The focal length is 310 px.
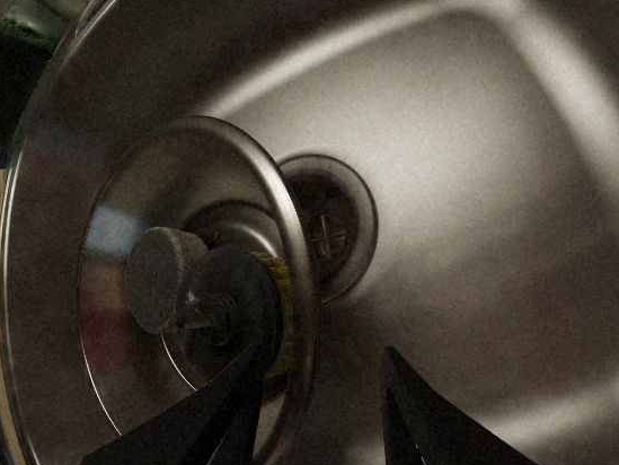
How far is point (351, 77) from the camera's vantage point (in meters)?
0.223

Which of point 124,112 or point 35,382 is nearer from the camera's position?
point 35,382

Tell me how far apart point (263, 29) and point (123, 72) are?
0.467 ft

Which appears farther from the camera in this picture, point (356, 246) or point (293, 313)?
point (356, 246)

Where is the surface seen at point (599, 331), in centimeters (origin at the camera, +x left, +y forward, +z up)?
(-17.4, 11.8, -5.6)

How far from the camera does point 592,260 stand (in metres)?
0.128

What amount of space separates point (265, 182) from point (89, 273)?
0.213m

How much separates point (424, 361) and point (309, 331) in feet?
0.314

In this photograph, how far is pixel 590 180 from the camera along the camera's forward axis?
0.439ft

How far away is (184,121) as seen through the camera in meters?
0.175

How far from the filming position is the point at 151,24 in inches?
7.89

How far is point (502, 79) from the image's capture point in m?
0.169

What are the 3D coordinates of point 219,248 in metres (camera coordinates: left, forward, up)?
(0.057, 0.189, -0.010)

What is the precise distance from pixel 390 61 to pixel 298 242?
177mm

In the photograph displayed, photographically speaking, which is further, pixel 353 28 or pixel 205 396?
pixel 353 28

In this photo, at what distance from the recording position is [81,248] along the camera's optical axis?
22.3 centimetres

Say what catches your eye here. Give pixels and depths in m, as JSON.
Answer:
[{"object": "grey round sponge", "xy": [176, 251], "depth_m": 0.211}, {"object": "dark green container", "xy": [2, 132], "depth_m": 0.224}]

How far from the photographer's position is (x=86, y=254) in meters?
0.226
